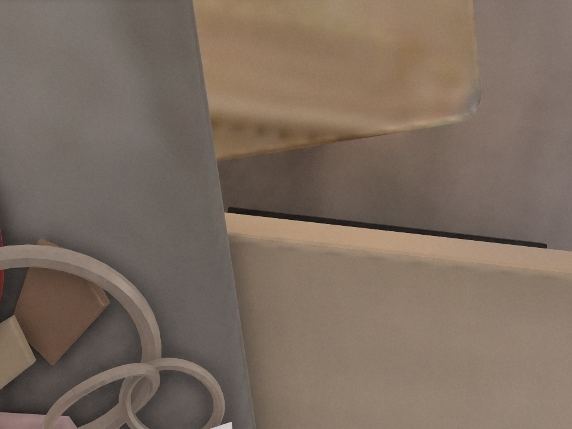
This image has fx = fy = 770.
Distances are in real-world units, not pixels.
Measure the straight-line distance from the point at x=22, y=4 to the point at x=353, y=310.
approx. 72 mm
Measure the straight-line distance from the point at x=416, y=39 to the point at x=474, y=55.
approx. 35 mm
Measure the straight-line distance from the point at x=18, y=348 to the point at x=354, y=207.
approx. 805 mm
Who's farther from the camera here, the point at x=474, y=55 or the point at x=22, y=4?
the point at x=474, y=55
